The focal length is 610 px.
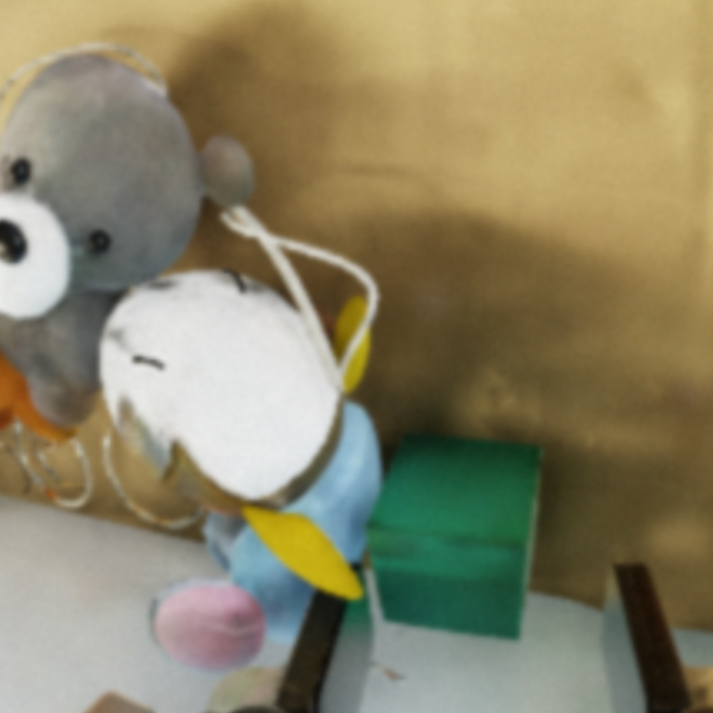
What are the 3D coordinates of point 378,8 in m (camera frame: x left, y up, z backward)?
(-0.001, 0.055, -0.087)

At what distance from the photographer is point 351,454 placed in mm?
115

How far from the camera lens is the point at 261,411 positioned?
82 millimetres

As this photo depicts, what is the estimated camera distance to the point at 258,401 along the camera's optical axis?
82 millimetres

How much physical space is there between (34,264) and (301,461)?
0.161 ft

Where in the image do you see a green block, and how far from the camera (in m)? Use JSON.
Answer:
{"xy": [431, 568], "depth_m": 0.106}

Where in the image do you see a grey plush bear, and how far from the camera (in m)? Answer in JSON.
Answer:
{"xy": [44, 271], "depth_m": 0.083}

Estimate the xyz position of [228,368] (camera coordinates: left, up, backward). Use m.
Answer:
(0.017, -0.001, -0.082)

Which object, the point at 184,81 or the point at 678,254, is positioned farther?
the point at 184,81

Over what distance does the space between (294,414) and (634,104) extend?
6.6cm

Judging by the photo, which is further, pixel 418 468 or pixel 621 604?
pixel 418 468

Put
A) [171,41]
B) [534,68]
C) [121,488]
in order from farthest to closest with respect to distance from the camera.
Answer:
[121,488] → [171,41] → [534,68]

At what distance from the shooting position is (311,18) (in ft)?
0.30

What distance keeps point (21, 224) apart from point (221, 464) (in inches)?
1.79

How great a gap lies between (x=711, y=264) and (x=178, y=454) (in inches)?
3.27

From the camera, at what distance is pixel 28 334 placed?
0.10m

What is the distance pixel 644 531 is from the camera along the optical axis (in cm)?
11.6

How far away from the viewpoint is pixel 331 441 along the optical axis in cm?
10.4

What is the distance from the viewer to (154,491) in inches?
6.65
